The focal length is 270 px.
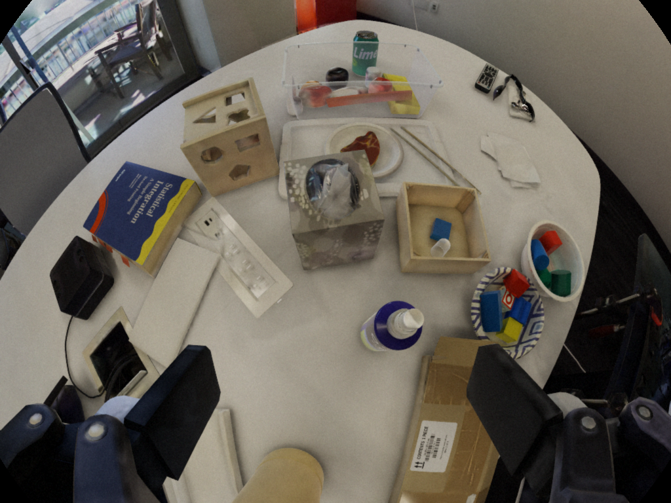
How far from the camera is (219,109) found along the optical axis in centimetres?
38.9

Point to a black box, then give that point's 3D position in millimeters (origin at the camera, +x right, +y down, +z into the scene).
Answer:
(73, 288), at (-480, 68, 328)

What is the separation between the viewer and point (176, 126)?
562mm

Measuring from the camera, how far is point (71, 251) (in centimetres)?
35.6

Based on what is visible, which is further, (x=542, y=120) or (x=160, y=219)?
(x=542, y=120)

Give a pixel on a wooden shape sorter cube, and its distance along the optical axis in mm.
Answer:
(234, 150), 393 mm

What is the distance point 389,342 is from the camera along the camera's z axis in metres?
0.249

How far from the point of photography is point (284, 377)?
0.359m

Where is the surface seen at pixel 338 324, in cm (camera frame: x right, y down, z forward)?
(0.4, 10.7, 39.0)

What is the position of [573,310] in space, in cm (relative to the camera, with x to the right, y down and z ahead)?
(47.7, 11.7, 38.7)

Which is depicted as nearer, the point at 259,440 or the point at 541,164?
the point at 259,440

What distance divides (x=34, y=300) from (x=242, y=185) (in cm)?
66.3

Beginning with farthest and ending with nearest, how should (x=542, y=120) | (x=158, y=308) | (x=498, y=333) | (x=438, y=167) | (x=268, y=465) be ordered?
(x=542, y=120) > (x=438, y=167) > (x=158, y=308) > (x=498, y=333) > (x=268, y=465)

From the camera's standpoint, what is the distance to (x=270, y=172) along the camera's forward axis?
0.476 meters

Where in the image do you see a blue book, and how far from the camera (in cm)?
(157, 198), 42.4 cm

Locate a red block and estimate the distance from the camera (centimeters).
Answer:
(519, 285), 35.4 centimeters

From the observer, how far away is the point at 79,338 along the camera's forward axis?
1.181ft

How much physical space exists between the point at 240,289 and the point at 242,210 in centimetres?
14.4

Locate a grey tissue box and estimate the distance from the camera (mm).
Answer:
(334, 197), 312 mm

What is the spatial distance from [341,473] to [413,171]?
1.742ft

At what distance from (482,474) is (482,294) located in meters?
0.272

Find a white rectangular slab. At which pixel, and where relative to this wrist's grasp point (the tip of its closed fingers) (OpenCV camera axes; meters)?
(185,277), offset (-0.254, 0.008, 0.318)

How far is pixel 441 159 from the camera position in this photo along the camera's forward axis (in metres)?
0.492
